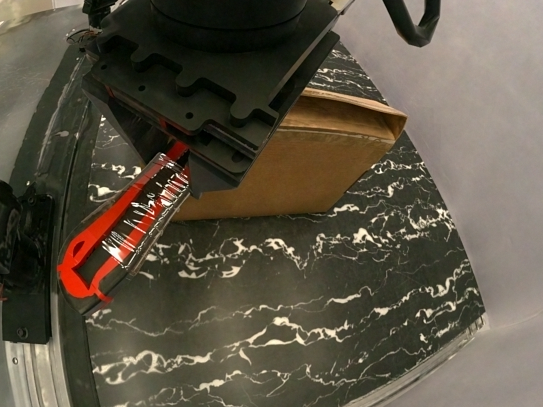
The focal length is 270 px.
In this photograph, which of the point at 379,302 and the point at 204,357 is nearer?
the point at 204,357

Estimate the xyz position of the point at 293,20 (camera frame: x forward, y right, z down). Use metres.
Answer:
(0.074, 0.007, -0.061)

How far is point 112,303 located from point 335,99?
1.069 ft

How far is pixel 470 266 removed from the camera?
1.534 ft

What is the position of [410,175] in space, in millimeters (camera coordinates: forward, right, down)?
(541, 313, -62)

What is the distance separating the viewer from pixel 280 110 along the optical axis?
0.306 feet

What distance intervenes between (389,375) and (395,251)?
211mm

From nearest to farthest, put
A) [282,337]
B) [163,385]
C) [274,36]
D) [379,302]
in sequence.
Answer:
[274,36]
[163,385]
[282,337]
[379,302]

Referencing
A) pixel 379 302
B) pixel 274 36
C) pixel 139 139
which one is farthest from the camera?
pixel 379 302

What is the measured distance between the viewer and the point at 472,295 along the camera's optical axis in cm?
43.0

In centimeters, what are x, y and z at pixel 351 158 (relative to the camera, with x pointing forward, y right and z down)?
(28.6, 9.0, -5.1)

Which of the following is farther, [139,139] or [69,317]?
[69,317]

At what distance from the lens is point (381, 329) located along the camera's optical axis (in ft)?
1.129

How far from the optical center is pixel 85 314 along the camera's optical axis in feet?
0.359

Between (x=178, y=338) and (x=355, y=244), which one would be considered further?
(x=355, y=244)

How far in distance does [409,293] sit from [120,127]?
0.455 metres

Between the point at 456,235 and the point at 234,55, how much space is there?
24.29 inches

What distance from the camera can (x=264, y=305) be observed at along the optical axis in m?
0.319

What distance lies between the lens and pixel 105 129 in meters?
0.374

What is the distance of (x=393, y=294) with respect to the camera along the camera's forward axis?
38.0cm

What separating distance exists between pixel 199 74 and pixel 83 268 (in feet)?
0.399

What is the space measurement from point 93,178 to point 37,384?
301 millimetres

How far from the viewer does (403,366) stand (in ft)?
1.052
